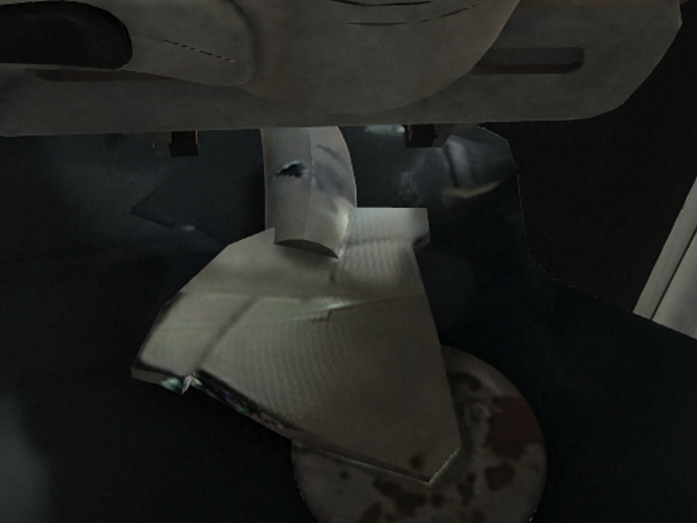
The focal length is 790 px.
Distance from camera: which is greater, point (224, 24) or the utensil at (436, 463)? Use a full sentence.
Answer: Of point (224, 24) and the utensil at (436, 463), the camera is farther from the utensil at (436, 463).
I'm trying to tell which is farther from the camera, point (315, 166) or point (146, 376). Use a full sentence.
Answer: Comparing point (315, 166) with point (146, 376), the object at greater depth is point (315, 166).
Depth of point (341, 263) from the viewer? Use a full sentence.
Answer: The depth of point (341, 263) is 271 mm.
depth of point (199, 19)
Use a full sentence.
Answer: Measured from the camera, point (199, 19) is 138 mm away.
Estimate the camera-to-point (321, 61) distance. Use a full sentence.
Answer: Point (321, 61) sits 146 mm from the camera.
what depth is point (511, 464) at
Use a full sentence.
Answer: In this image, the depth of point (511, 464) is roughly 241 mm.
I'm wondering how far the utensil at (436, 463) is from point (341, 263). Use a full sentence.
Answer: The distance of point (341, 263) from the utensil at (436, 463) is about 75 mm.
